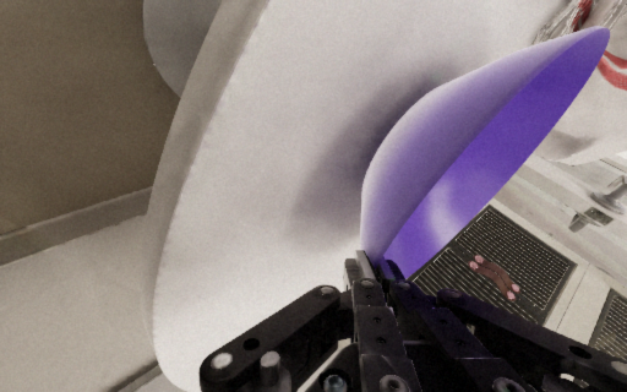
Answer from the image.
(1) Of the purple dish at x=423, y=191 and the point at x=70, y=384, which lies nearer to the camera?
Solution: The purple dish at x=423, y=191, it seems.
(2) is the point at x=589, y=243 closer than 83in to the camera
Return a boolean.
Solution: True
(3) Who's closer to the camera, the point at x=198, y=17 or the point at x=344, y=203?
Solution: The point at x=344, y=203, I think.
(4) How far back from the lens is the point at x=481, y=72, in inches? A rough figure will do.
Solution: Roughly 5in from the viewpoint.
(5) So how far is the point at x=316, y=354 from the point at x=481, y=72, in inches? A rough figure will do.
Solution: I get 6in.
